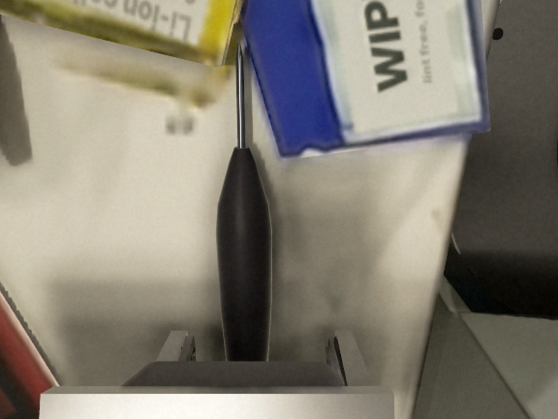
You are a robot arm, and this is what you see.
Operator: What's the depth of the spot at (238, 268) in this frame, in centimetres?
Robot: Roughly 10.9 cm.
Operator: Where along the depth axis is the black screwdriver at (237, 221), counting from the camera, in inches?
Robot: It's about 4.2 in away.
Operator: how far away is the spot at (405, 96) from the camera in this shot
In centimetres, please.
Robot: 10.6 cm or so.
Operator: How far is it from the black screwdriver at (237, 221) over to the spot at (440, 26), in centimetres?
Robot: That's roughly 6.4 cm.
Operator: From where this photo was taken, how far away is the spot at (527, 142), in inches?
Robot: The spot at (527, 142) sits about 20.5 in away.
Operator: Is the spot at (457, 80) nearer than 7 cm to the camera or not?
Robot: no
